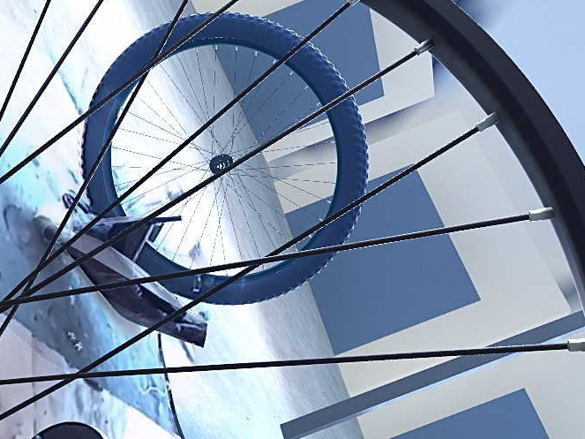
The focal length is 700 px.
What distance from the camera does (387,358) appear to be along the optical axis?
0.772 feet

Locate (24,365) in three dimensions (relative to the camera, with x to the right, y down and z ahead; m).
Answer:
(-0.464, 0.252, 1.207)

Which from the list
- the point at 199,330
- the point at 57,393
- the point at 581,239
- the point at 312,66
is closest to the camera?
the point at 581,239

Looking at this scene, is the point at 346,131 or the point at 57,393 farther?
the point at 346,131

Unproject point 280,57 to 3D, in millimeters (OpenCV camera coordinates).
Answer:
(-31, -406, 1757)

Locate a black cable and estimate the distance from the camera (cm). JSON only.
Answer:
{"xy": [171, 404], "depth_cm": 189.9}

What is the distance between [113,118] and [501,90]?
1.694m

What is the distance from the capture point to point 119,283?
0.817 ft

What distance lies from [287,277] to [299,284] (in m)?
0.043

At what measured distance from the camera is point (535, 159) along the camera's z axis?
0.242m

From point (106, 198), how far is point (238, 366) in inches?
66.40

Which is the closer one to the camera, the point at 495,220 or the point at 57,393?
the point at 495,220

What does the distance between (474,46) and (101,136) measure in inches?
66.15

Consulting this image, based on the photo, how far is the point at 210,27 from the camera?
5.725 feet

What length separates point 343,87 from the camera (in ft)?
5.693

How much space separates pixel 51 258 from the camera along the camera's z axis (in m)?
0.310

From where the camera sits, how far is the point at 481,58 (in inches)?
10.45

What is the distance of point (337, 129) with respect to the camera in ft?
5.760
